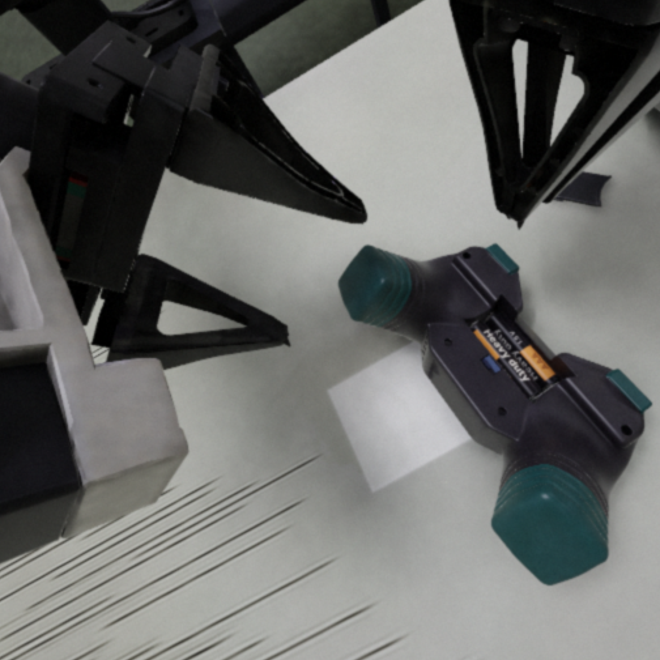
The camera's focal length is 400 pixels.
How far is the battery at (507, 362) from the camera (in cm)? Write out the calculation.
Actual size ≈ 4.3 cm
Edge pixels: (475, 324), (535, 394)
Size in pixels = √((535 − 475)² + (394 − 324)²) = 92 px
Distance from the camera = focal length × actual size / size in pixels = 400 × 4.3 / 92 = 18.7 cm
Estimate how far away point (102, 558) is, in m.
0.244
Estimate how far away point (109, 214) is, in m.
0.112
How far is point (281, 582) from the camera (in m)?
0.214
